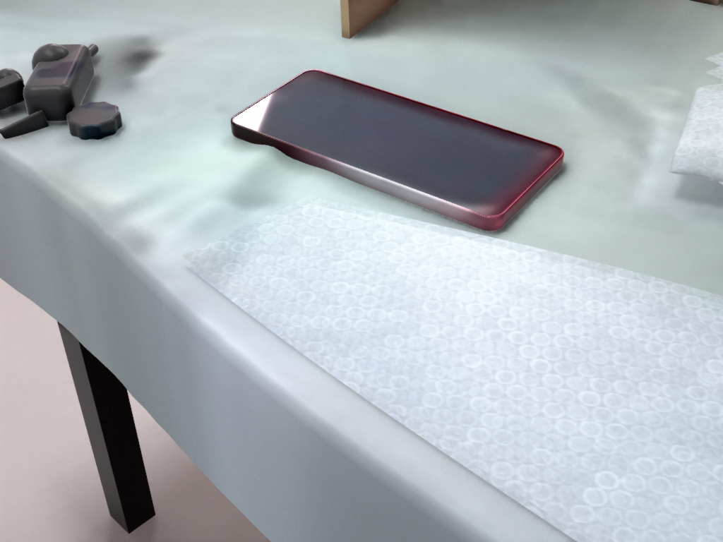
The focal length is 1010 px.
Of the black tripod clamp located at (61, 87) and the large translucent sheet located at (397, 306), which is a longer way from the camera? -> the black tripod clamp
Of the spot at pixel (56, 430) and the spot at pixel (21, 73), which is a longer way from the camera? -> the spot at pixel (56, 430)
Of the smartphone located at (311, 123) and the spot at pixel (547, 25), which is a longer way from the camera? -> the spot at pixel (547, 25)
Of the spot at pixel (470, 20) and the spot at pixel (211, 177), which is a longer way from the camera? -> the spot at pixel (470, 20)
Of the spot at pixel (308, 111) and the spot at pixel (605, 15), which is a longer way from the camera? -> the spot at pixel (605, 15)
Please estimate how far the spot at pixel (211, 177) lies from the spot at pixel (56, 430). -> 66.3 cm
